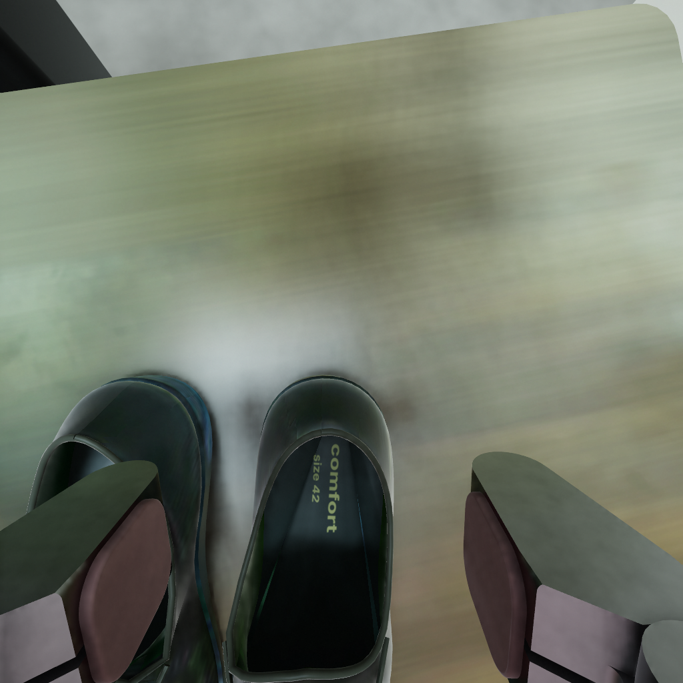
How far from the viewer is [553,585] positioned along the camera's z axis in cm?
6.0

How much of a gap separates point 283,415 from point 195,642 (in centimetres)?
14.3

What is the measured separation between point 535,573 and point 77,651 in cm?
8.8

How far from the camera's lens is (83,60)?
387mm

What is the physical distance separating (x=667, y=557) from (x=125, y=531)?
0.112 meters

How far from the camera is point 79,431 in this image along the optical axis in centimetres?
15.0

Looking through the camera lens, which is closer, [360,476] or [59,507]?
[59,507]

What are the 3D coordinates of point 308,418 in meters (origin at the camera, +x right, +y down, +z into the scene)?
(-0.015, 0.035, 0.158)

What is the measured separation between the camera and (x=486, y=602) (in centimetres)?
8.0

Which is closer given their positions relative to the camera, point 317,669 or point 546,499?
point 546,499

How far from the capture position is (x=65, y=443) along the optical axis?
0.627 feet

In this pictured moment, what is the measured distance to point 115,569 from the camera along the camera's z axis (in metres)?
0.074

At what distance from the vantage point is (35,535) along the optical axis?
7.6 centimetres

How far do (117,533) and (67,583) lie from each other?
14 millimetres

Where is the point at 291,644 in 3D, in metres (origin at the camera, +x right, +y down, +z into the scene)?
(-0.029, 0.176, 0.200)

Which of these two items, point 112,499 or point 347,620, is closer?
point 112,499

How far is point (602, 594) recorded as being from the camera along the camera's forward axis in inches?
2.30
